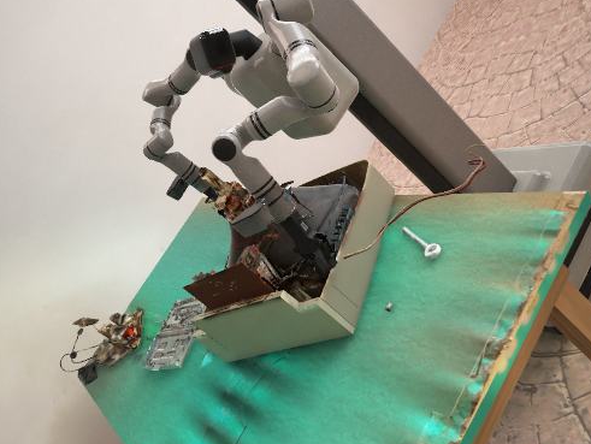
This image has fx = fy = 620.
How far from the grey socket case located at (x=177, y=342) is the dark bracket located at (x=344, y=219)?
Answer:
Roughly 0.8 m.
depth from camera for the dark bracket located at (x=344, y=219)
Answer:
Roughly 1.4 m.
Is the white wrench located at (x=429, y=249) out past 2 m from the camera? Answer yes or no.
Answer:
No.
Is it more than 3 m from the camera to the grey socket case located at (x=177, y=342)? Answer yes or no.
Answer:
No.
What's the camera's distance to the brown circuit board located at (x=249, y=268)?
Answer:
Roughly 1.4 m.
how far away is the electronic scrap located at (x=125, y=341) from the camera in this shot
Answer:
Roughly 2.3 m.
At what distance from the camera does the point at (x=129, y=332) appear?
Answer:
Roughly 2.3 m.
